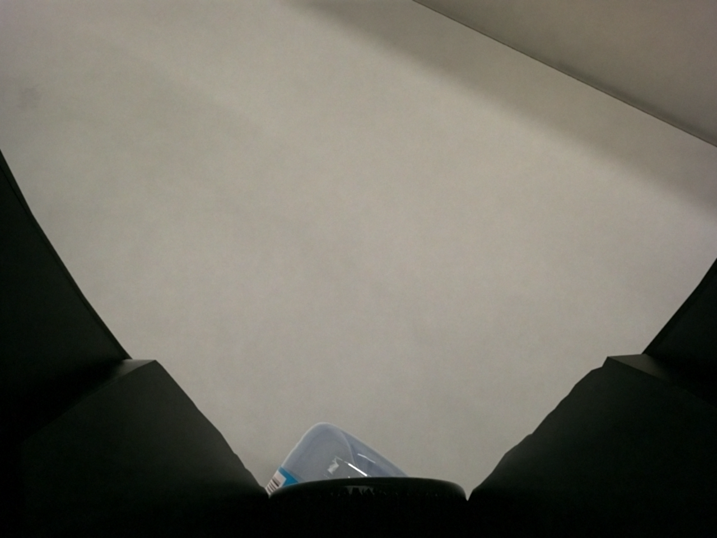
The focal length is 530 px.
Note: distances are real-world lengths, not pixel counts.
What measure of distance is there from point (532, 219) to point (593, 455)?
0.31 m

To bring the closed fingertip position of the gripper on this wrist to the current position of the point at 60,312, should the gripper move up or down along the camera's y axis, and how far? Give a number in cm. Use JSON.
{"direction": "up", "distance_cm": 3.4}

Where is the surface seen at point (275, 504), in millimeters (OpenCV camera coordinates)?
(-12, 34, 75)

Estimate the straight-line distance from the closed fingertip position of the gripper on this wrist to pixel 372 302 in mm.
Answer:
205

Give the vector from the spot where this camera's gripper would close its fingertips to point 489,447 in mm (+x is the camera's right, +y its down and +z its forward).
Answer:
(63, 52, 172)

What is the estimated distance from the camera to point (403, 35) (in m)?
0.41

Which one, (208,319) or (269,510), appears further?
(208,319)

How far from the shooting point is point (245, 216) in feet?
1.03

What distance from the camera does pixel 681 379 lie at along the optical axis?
3.3 cm

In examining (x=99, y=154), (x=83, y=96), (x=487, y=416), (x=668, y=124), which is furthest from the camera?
(x=668, y=124)

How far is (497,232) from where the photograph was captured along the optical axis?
1.067ft

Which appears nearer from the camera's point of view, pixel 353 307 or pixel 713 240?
pixel 353 307

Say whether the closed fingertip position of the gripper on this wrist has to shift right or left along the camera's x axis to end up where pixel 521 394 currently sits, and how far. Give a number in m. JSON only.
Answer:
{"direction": "right", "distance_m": 0.084}

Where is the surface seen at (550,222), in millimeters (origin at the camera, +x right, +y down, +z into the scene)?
(121, -30, 334)

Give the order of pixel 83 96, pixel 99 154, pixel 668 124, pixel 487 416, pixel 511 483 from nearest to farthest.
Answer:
1. pixel 511 483
2. pixel 487 416
3. pixel 99 154
4. pixel 83 96
5. pixel 668 124

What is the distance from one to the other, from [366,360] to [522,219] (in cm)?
13.9

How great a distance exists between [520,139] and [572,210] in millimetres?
64

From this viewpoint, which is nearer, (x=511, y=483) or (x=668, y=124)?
(x=511, y=483)

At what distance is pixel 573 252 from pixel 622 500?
31.0cm

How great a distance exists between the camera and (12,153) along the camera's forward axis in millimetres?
318

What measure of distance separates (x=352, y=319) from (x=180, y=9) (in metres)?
0.28

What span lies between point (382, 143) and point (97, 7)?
9.43 inches

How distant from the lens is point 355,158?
0.34 meters

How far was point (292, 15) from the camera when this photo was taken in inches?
16.07

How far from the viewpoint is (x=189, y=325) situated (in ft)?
0.91

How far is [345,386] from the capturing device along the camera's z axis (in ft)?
0.88

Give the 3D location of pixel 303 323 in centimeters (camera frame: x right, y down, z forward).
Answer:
(-3.0, 2.9, 28.3)
